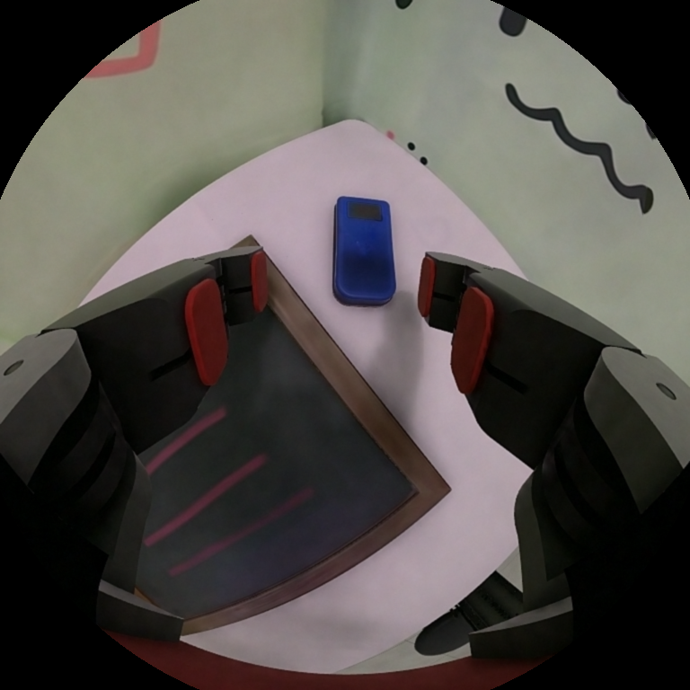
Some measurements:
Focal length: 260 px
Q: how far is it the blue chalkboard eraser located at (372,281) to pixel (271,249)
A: 101mm.
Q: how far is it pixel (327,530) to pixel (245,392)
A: 141mm.
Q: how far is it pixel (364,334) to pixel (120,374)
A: 195mm.
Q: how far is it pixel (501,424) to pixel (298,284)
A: 200mm.
